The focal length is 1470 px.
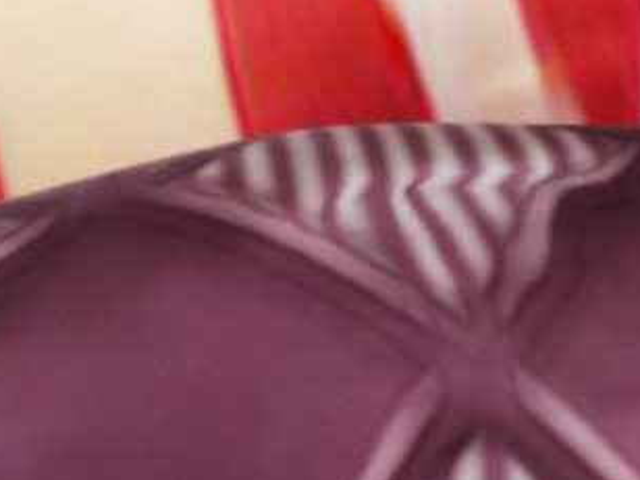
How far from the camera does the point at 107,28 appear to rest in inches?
13.35

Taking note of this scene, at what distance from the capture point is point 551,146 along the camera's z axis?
0.195 meters

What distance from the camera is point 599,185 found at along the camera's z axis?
0.185 meters

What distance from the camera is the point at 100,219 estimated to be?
18.4cm

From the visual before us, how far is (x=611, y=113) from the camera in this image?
356mm

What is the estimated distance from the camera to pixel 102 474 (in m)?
0.157

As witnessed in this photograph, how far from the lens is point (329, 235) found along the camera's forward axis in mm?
177

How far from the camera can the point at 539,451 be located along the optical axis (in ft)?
0.525
